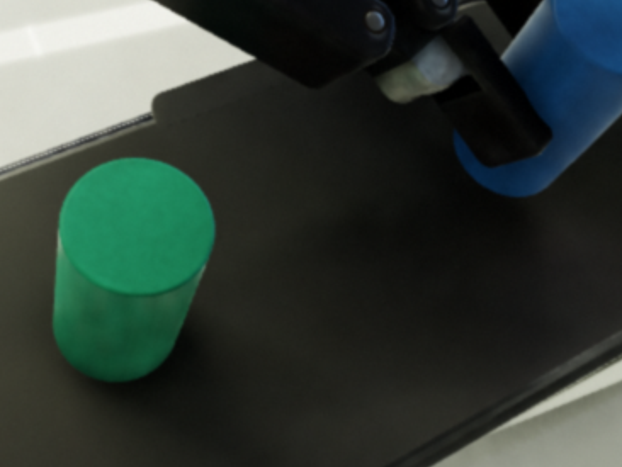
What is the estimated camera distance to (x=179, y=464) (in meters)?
0.240

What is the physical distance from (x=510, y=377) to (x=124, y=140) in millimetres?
121

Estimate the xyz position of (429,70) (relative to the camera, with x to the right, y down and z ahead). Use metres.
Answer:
(0.027, -0.037, 0.230)

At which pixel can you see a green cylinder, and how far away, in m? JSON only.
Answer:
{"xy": [116, 321], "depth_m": 0.204}

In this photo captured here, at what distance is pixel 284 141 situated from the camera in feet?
0.931

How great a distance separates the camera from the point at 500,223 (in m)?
0.291

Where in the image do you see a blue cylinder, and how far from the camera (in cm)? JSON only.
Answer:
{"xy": [570, 50], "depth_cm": 22.2}

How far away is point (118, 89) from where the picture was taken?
527 millimetres

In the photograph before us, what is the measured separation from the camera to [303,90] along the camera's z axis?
29.2 cm

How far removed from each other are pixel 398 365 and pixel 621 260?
0.079 m

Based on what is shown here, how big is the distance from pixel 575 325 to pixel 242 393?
0.097 metres

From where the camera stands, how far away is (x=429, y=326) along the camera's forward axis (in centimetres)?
27.2

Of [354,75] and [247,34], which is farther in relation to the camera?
[354,75]

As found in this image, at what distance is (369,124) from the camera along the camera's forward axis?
0.293 metres

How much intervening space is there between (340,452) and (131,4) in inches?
14.40

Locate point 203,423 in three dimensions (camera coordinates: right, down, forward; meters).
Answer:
(-0.026, 0.046, 0.246)

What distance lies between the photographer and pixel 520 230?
0.957 ft

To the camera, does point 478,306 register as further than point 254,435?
Yes
